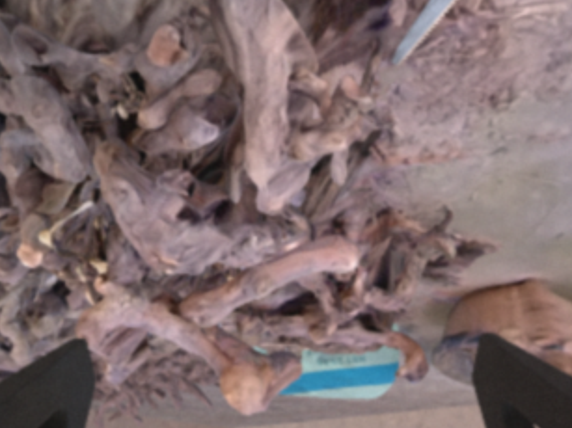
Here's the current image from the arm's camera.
Between the big knobbed root located at <116, 322> and the thick root located at <204, 313>, the distance is 10.7 centimeters.
Seen from the camera, the big knobbed root located at <116, 322> lies at a depth of 55.8 centimeters.
Of the pair the spot at pixel <492, 354> and the thick root located at <204, 313>, the one farther out is the thick root located at <204, 313>.
Of the spot at pixel <250, 149> and the spot at pixel <511, 280>, the one in front from the camera's view is the spot at pixel <250, 149>.
The spot at pixel <401, 79> is at a depth of 73.6 centimeters.
Going straight from the spot at pixel <511, 280> to the spot at pixel <550, 86> covers 76.4 centimeters.
The z-distance from the camera to the spot at pixel <550, 86> is 75.6 centimeters.
